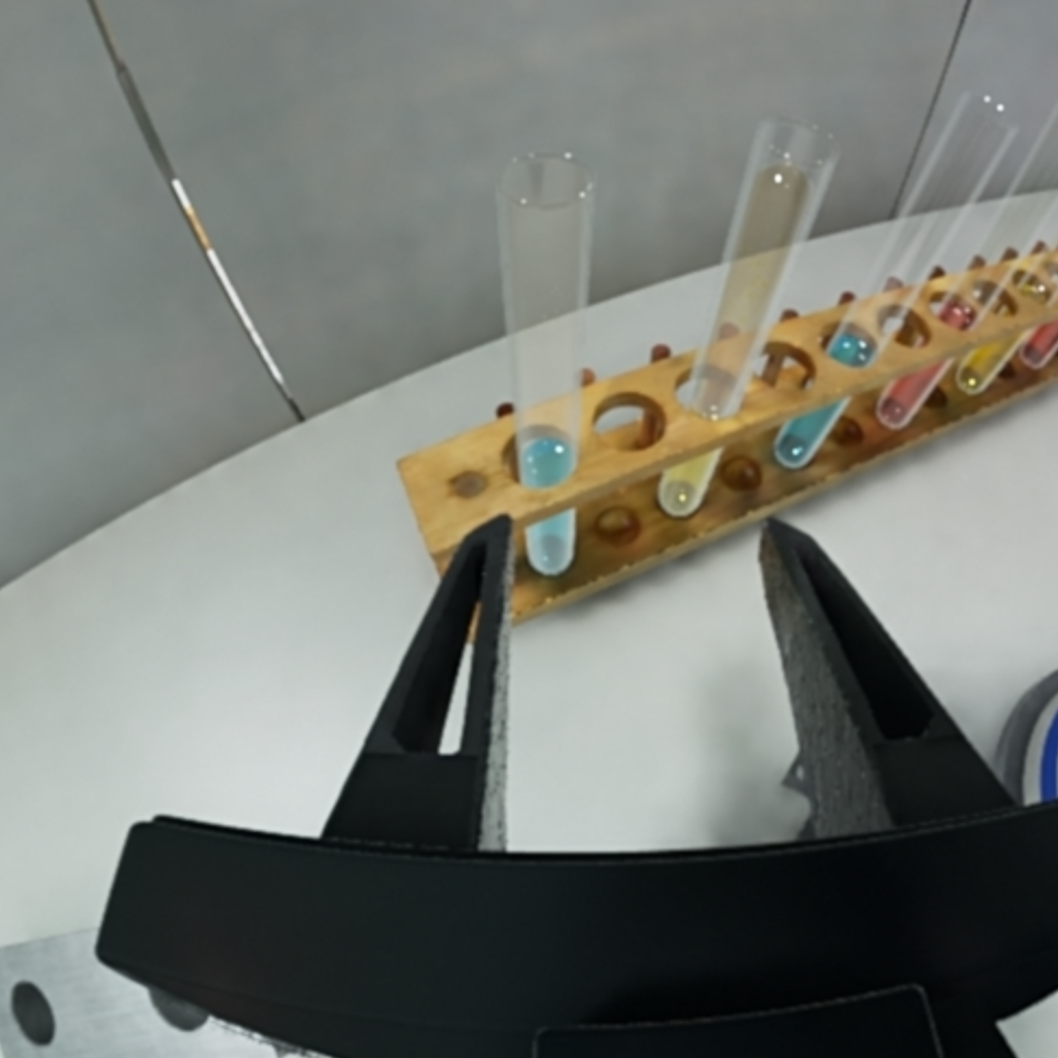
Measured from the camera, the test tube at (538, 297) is 12 centimeters away.
